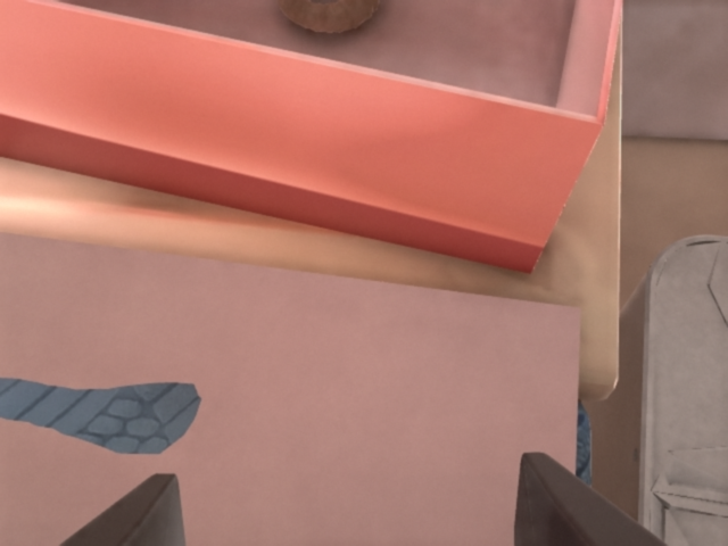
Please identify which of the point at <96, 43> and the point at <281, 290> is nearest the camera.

the point at <96, 43>

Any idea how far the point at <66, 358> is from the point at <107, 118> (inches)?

4.1 in

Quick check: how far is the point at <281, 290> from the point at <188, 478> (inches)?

3.5 in

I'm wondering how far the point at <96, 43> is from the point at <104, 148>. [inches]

3.0 in

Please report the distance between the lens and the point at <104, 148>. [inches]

14.9 in

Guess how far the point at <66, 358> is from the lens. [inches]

14.3 in

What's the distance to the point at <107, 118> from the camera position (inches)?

14.0 in

